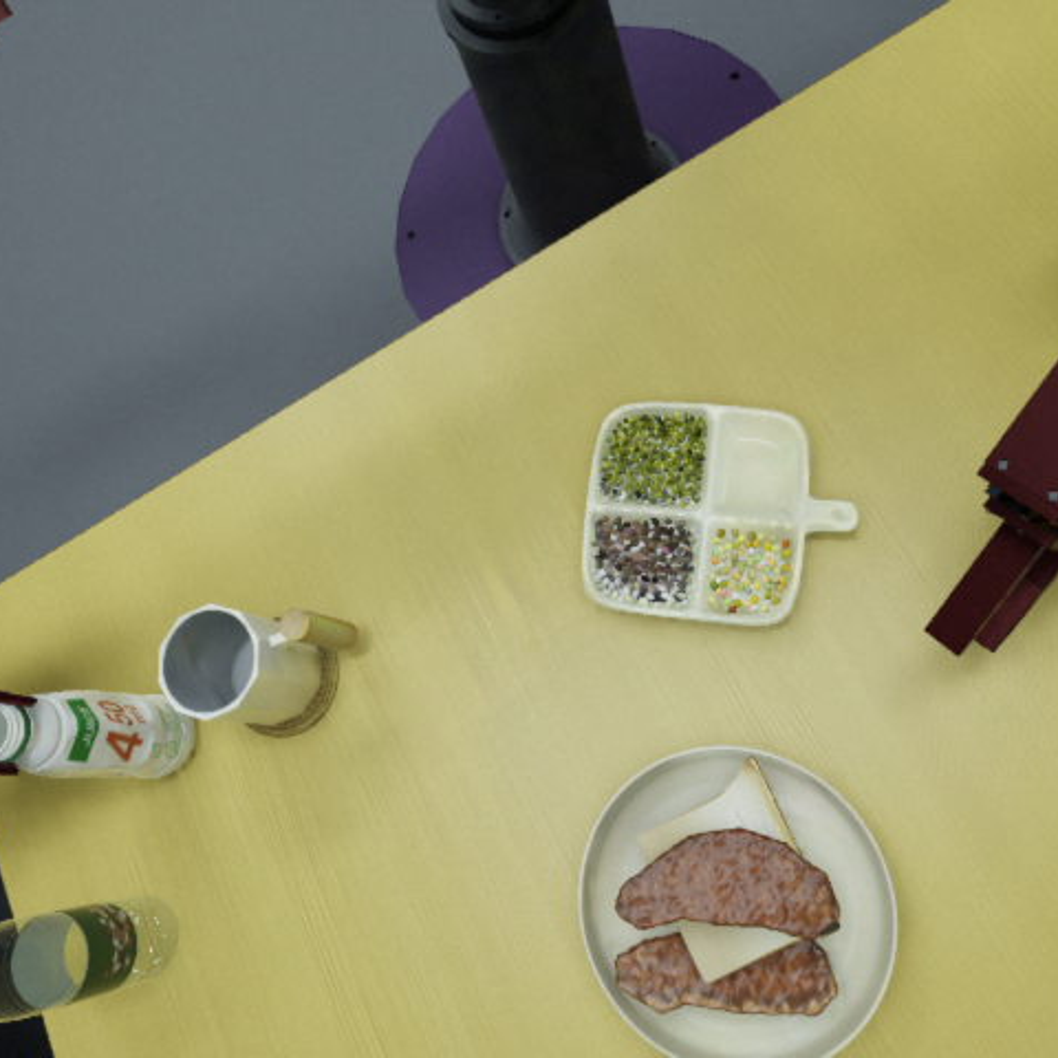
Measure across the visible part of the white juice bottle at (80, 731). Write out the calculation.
True span: about 6.2 cm
Edges: (80, 692), (80, 778)
Span in the image = 778 - 692 = 86 px
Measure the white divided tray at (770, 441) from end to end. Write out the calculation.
True span: about 19.7 cm
Edges: (586, 498), (854, 528)
Span in the image = sqrt((854 - 586)^2 + (528 - 498)^2) = 270 px
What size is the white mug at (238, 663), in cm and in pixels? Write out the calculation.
True span: about 12.3 cm
Edges: (159, 660), (319, 668)
Span in the image = sqrt((319 - 159)^2 + (668 - 660)^2) = 160 px
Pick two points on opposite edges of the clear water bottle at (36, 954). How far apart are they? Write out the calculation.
True span: about 6.3 cm
Edges: (27, 914), (50, 1009)
Span in the image = sqrt((50 - 27)^2 + (1009 - 914)^2) = 98 px
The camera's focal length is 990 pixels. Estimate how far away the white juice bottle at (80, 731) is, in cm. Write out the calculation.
Depth = focal length * true span / span in the image = 990 * 6.2 / 86 = 71.4 cm
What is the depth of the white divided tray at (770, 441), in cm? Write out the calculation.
Depth = focal length * true span / span in the image = 990 * 19.7 / 270 = 72.2 cm
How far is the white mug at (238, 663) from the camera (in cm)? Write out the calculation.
Depth = focal length * true span / span in the image = 990 * 12.3 / 160 = 76.1 cm
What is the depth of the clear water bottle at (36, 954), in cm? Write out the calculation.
Depth = focal length * true span / span in the image = 990 * 6.3 / 98 = 63.6 cm
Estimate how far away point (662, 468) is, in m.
0.760
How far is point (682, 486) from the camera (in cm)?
75.3
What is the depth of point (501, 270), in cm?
133.6
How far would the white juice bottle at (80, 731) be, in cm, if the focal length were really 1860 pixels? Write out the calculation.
Depth = focal length * true span / span in the image = 1860 * 6.2 / 86 = 134.1 cm
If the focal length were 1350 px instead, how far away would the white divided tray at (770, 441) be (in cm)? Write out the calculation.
Depth = focal length * true span / span in the image = 1350 * 19.7 / 270 = 98.5 cm
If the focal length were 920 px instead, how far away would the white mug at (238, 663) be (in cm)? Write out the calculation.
Depth = focal length * true span / span in the image = 920 * 12.3 / 160 = 70.7 cm
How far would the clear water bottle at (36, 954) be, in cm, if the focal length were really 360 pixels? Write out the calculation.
Depth = focal length * true span / span in the image = 360 * 6.3 / 98 = 23.1 cm
